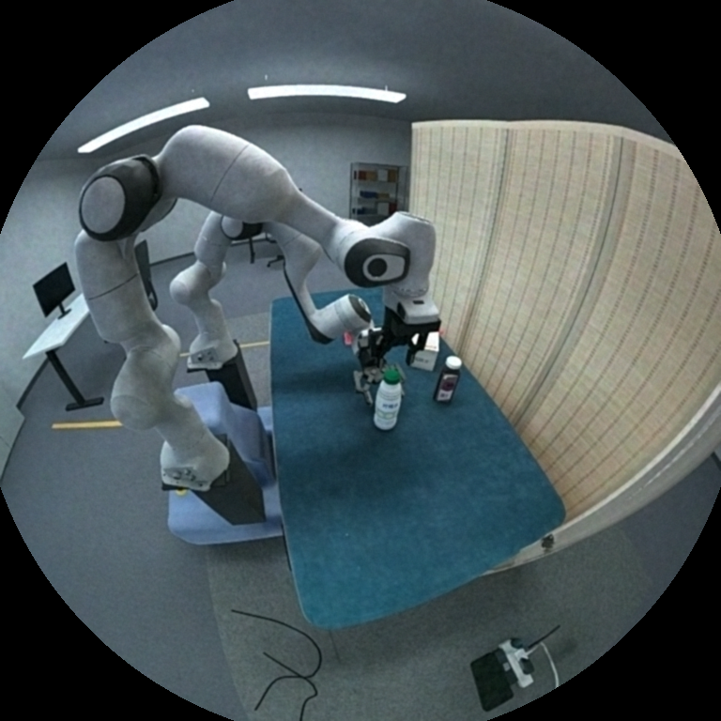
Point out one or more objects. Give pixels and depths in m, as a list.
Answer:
- dark brown bottle [447,375]: 0.756 m
- white bottle [387,399]: 0.658 m

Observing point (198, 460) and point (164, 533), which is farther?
point (164, 533)

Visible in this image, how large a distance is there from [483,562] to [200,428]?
726mm

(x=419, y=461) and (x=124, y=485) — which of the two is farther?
(x=124, y=485)

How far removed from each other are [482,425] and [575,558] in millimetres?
1272

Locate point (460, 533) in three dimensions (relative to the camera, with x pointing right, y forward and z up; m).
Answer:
(0.236, 0.497, -0.409)

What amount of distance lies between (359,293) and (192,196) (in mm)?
1221

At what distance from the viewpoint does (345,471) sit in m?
0.633

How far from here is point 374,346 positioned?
0.553 m

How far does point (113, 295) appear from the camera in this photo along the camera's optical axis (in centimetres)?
25.8

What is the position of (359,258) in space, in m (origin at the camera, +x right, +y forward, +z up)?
(-0.002, 0.378, 0.154)

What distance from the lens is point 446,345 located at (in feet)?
3.536

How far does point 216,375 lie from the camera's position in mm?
956

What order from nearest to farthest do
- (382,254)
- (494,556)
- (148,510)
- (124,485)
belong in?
(382,254), (494,556), (148,510), (124,485)

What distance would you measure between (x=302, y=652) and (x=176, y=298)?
150.3 cm

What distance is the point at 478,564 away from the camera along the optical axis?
43.0 centimetres

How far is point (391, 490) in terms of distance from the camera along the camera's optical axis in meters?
0.594

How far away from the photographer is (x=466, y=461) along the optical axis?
65.6 cm
